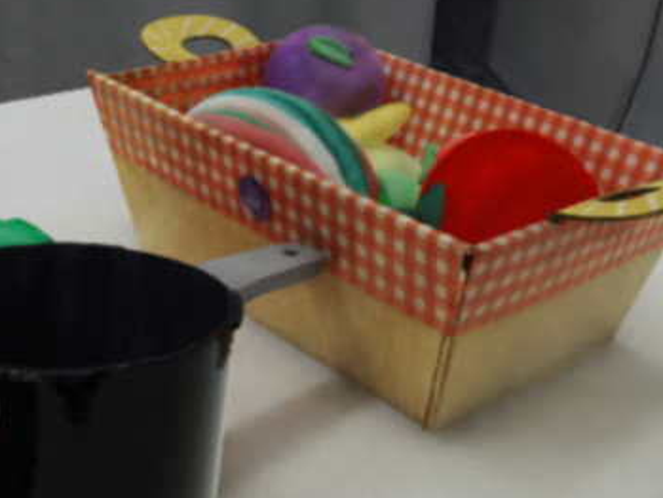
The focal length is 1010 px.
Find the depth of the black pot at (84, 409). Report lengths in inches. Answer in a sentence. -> It's roughly 11 inches from the lens.
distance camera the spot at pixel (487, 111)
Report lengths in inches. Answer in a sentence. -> The depth is 22 inches.
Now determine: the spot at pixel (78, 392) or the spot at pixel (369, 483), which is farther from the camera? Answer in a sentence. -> The spot at pixel (369, 483) is further away.
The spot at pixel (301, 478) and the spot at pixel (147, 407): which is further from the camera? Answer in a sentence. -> The spot at pixel (301, 478) is the farther one.
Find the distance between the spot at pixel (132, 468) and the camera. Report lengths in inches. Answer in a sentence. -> I'd say 12 inches.
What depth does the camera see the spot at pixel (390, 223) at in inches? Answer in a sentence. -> The spot at pixel (390, 223) sits about 15 inches away.
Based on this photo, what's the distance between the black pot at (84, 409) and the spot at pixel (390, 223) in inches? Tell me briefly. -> Close to 6 inches.
